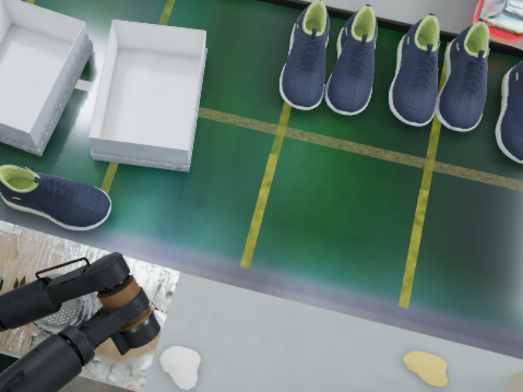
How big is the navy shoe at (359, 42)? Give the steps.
Real span ~ 26.8 cm
Opposite edges: (342, 114), (369, 4)
Apparent span = sqrt((369 - 342)**2 + (114 - 4)**2) = 113 px
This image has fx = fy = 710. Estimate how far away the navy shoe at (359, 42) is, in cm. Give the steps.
Depth = focal length * real span / apparent span = 710 * 26.8 / 113 = 168.4 cm
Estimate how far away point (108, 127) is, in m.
1.685
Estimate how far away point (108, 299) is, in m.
1.095
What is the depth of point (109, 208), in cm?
157.4
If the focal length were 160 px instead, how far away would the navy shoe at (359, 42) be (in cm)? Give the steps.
Depth = focal length * real span / apparent span = 160 * 26.8 / 113 = 37.9 cm
